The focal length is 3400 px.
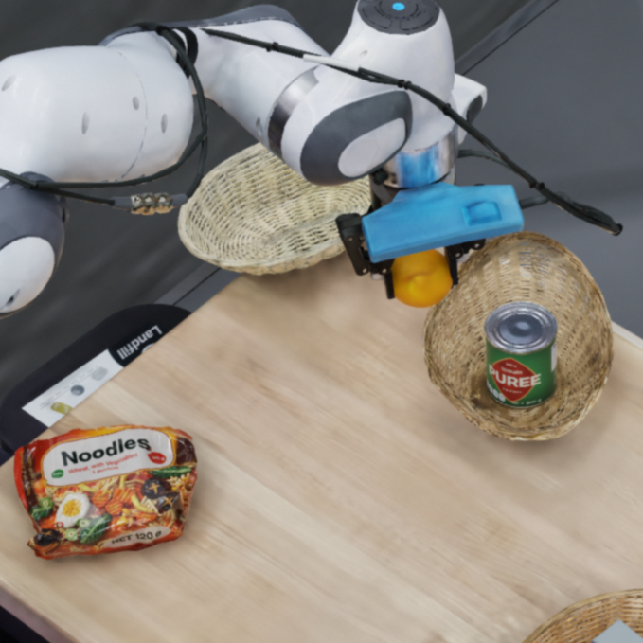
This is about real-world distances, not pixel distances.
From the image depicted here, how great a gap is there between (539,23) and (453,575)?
82.59 inches

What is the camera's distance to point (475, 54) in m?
4.957

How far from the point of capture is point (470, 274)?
320.4cm

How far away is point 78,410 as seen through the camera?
319.5cm

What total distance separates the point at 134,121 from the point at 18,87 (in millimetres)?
100

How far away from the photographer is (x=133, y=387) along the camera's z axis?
3209 millimetres

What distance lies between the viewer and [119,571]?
305.5cm

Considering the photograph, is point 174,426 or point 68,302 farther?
point 68,302

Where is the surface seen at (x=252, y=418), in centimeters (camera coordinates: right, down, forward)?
(-6.4, 9.0, 316.9)

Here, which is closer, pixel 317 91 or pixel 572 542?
pixel 317 91

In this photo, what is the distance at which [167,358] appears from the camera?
3.232 metres

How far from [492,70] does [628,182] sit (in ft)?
1.001

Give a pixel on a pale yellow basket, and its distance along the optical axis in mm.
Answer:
(248, 240), 3324 mm

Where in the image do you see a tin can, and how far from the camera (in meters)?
[529,382], 3.114 meters

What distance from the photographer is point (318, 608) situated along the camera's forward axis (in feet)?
9.863

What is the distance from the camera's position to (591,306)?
3.169m

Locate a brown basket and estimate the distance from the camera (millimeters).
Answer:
(494, 416), 3140 millimeters

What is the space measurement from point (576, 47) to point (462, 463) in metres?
1.937

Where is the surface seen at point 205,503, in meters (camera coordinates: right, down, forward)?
(-0.106, 0.166, 3.102)

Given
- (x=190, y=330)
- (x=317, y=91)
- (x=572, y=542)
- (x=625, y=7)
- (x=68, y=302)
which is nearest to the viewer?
(x=317, y=91)

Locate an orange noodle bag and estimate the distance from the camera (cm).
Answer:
(120, 508), 305.3 cm
